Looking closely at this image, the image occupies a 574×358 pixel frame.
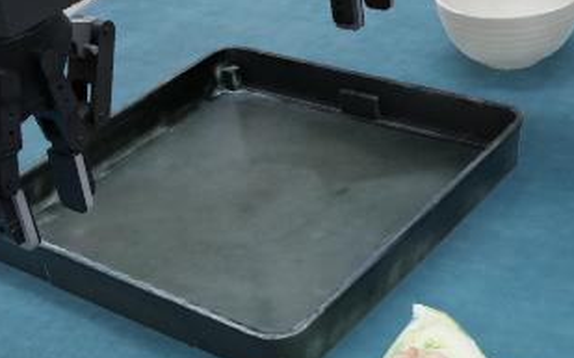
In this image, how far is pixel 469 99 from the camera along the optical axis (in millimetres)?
762

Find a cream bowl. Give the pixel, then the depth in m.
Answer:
(478,23), 0.826 m

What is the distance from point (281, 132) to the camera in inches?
32.55

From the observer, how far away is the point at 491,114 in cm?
75.6

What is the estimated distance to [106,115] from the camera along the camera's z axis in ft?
1.978

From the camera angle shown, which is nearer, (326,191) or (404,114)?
(326,191)

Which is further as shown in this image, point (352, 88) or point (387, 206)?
point (352, 88)

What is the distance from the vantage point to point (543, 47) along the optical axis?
83.8 cm

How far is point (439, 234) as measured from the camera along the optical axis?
677 mm

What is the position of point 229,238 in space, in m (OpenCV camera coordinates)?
(-0.038, 0.039, 0.714)

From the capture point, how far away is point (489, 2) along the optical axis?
92.1cm

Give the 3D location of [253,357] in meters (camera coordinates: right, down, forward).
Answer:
(-0.018, 0.097, 0.590)

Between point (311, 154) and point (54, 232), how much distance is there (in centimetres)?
19.1

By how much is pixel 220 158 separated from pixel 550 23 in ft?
0.886

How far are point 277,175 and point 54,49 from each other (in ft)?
0.809

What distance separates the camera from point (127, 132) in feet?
2.718

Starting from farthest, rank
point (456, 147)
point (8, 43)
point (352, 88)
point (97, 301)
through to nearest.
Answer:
point (352, 88)
point (456, 147)
point (97, 301)
point (8, 43)

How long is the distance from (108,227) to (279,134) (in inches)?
6.16
